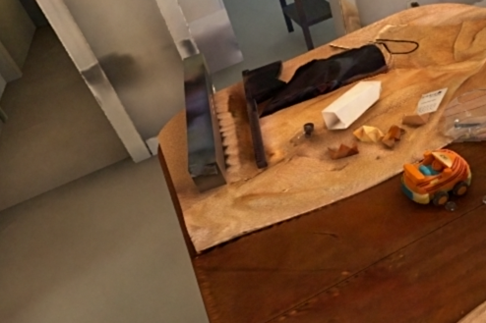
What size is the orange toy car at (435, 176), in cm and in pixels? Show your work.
True span: about 11.9 cm
Edges: (406, 193), (465, 161)
Apparent span = sqrt((465 - 406)^2 + (193 - 161)^2) = 67 px
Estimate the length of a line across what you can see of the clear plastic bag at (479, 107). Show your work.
True span: about 10.7 cm
Edges: (477, 89), (485, 140)
Apparent span = sqrt((485 - 477)^2 + (140 - 89)^2) = 52 px
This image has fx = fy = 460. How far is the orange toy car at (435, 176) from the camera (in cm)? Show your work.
Depth = focal length * true span / apparent span = 460 * 11.9 / 67 = 81.7 cm
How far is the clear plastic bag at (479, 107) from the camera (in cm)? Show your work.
Depth = focal length * true span / apparent span = 460 * 10.7 / 52 = 94.7 cm
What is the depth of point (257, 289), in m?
0.771
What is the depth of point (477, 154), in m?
0.894
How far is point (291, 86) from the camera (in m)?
1.169
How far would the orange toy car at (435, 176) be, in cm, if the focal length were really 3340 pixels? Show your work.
Depth = focal length * true span / apparent span = 3340 * 11.9 / 67 = 593.2 cm
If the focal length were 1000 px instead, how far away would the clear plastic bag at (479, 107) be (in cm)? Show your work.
Depth = focal length * true span / apparent span = 1000 * 10.7 / 52 = 205.8 cm
